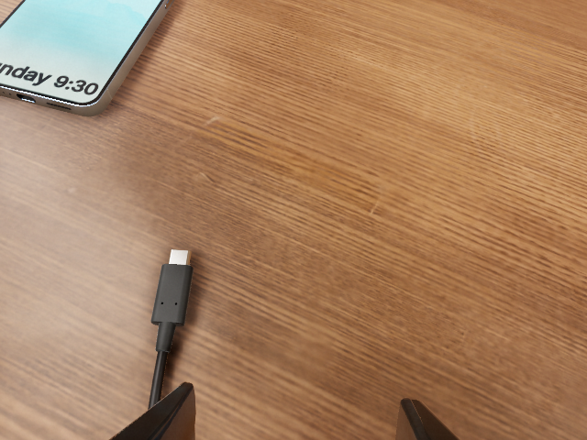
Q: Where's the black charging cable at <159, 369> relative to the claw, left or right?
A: left
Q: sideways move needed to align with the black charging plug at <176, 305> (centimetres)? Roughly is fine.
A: I'd say 5 centimetres to the left.
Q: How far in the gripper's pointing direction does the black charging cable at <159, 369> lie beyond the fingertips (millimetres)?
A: 43 millimetres.
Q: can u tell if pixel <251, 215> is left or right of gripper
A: My answer: left.
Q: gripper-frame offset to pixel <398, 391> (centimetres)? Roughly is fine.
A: Move the gripper 3 centimetres to the right, 4 centimetres down and 5 centimetres forward.
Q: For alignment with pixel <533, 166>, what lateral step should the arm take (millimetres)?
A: It's 109 millimetres to the right.
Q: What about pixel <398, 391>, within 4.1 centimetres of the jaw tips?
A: no
